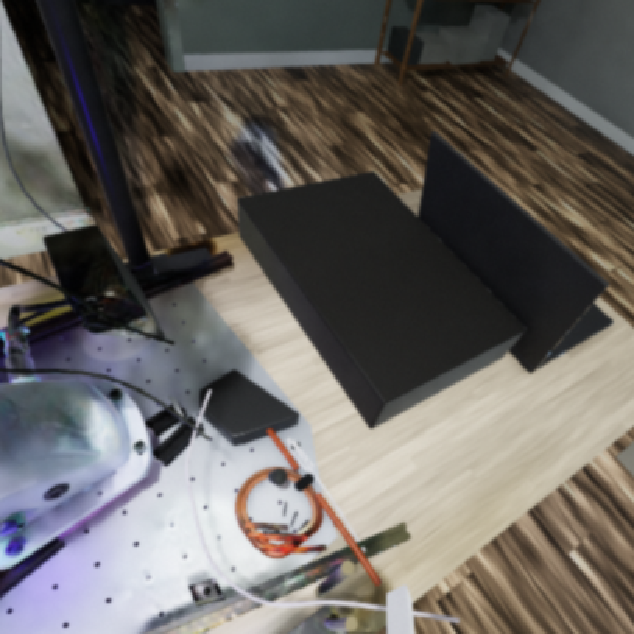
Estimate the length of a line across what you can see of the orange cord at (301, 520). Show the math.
Physical size: about 9.4 cm
Edge pixels: (258, 549), (328, 503)
Apparent size = sqrt((328 - 258)^2 + (549 - 503)^2) = 84 px
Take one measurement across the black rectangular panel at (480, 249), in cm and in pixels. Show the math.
Physical size: about 41.5 cm
Edge pixels: (420, 197), (584, 340)
Apparent size = sqrt((584 - 420)^2 + (340 - 197)^2) = 218 px
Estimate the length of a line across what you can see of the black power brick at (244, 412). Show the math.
Physical size: about 8.2 cm
Edge pixels: (226, 439), (261, 388)
Apparent size = sqrt((261 - 226)^2 + (439 - 388)^2) = 62 px
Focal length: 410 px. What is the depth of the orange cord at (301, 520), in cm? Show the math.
Distance = focal length * physical size / apparent size = 410 * 9.4 / 84 = 45.9 cm
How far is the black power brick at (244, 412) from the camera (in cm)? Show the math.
Distance = focal length * physical size / apparent size = 410 * 8.2 / 62 = 54.2 cm
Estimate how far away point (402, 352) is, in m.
0.599
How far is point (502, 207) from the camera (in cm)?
60.1
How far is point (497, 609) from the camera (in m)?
1.186
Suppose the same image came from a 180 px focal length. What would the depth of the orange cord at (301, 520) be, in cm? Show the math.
Distance = focal length * physical size / apparent size = 180 * 9.4 / 84 = 20.1 cm
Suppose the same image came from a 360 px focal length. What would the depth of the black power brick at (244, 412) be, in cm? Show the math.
Distance = focal length * physical size / apparent size = 360 * 8.2 / 62 = 47.6 cm
